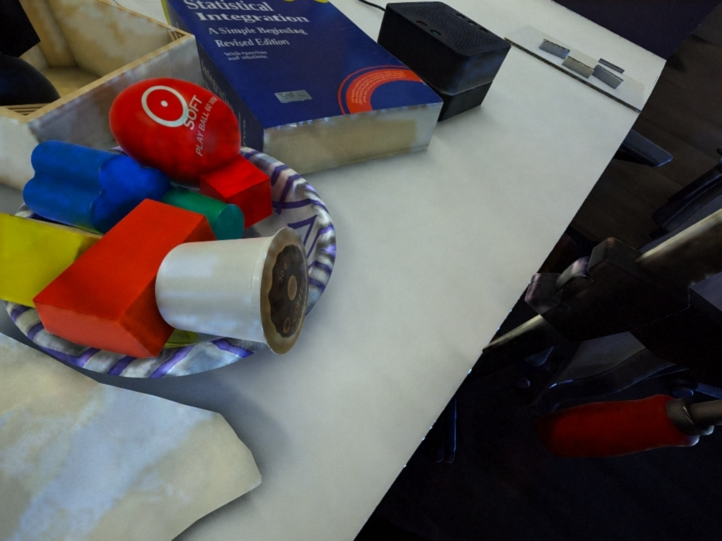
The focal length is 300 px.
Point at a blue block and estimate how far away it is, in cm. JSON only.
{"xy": [77, 177], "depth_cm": 12.9}
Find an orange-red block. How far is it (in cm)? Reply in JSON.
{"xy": [104, 299], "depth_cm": 10.0}
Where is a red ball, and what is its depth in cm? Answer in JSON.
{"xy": [152, 114], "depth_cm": 13.7}
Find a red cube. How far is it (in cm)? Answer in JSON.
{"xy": [233, 187], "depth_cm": 16.3}
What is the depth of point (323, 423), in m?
0.16
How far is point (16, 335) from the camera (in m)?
0.14
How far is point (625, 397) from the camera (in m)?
1.12
